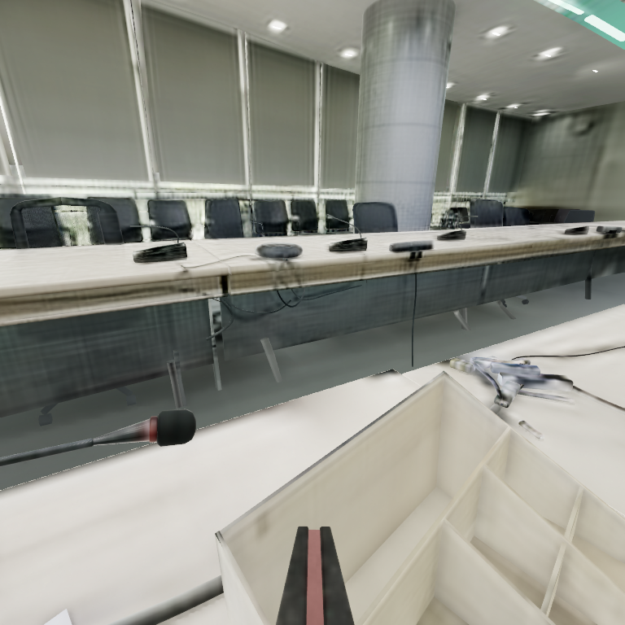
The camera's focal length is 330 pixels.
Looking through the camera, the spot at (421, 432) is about 28 cm away.
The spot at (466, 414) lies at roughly 29 cm from the camera.
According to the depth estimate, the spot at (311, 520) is 20 cm from the camera.
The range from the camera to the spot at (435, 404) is 29 cm.
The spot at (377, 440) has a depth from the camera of 23 cm.
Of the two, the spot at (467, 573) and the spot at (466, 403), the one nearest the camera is the spot at (467, 573).
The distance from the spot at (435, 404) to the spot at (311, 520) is 15 cm.
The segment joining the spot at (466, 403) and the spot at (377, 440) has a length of 10 cm.
